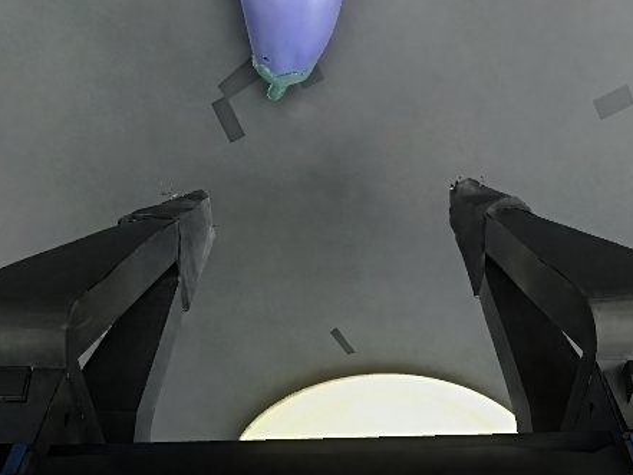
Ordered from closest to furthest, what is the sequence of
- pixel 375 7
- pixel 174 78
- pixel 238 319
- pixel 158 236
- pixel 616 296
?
pixel 616 296, pixel 158 236, pixel 375 7, pixel 174 78, pixel 238 319

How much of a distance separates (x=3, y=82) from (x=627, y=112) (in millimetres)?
253

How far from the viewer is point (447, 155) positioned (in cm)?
26.5

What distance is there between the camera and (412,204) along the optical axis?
279 mm

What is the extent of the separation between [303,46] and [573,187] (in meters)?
0.132

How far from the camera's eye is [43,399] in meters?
0.092

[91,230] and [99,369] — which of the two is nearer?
[99,369]

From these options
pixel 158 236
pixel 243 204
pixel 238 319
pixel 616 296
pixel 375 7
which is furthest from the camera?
pixel 238 319

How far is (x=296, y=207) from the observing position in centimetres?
28.4

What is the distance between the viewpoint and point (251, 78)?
0.254 meters

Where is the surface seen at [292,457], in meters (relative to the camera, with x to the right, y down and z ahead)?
(-0.003, 0.029, 0.088)

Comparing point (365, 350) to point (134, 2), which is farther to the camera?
point (365, 350)

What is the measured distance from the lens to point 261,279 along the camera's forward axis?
30.6cm

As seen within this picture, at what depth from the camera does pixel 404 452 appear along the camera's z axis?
88mm

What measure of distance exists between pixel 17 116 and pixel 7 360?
0.205 m

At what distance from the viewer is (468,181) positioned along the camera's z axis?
6.33 inches

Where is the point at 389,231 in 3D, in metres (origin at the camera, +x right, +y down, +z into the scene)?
(0.033, -0.003, 0.287)

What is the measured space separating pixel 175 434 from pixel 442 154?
21.9cm

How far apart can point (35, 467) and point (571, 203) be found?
0.240m

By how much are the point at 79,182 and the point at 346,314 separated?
0.137 metres

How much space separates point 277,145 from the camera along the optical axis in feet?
0.883

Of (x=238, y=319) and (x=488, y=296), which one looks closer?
(x=488, y=296)

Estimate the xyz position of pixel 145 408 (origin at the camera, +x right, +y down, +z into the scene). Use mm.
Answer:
(-34, 34, 131)
